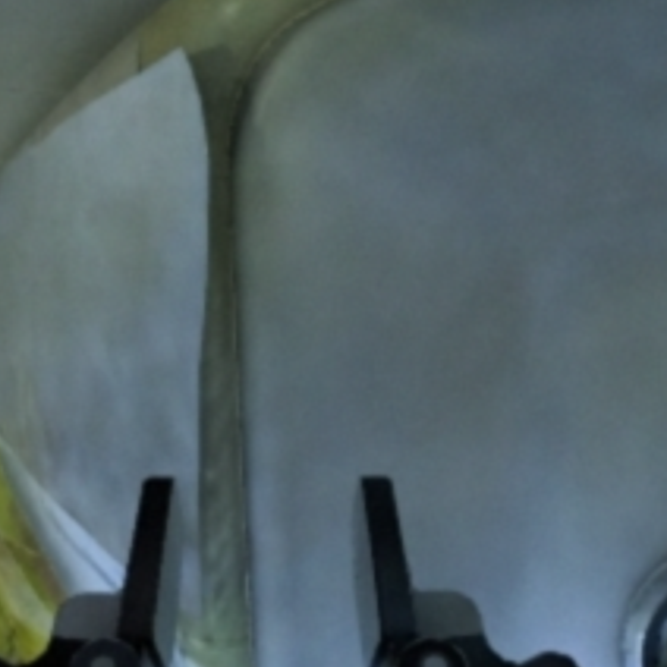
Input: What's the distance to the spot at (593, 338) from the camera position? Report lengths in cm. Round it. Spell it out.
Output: twenty-six centimetres
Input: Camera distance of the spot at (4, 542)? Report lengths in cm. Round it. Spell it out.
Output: twenty-seven centimetres
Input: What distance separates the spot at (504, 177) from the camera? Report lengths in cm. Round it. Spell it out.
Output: twenty-one centimetres
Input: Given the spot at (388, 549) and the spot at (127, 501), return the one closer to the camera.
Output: the spot at (388, 549)
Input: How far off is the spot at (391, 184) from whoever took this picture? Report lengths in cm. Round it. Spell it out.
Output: twenty centimetres
